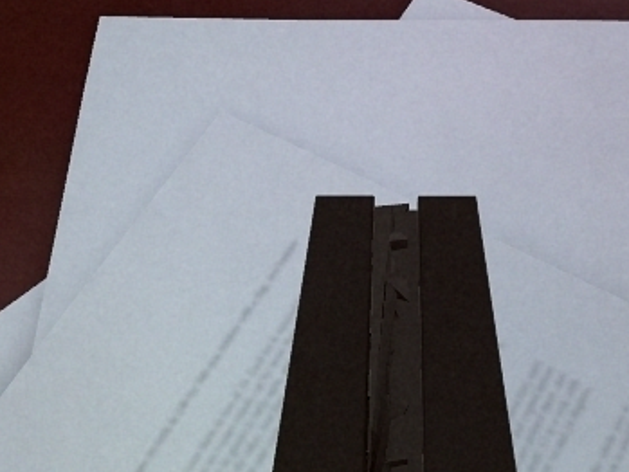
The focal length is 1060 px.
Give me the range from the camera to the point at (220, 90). Approx. 380 mm.
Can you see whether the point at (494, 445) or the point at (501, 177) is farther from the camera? The point at (501, 177).
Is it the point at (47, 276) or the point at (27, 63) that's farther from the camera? The point at (27, 63).
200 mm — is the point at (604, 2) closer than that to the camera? Nope.
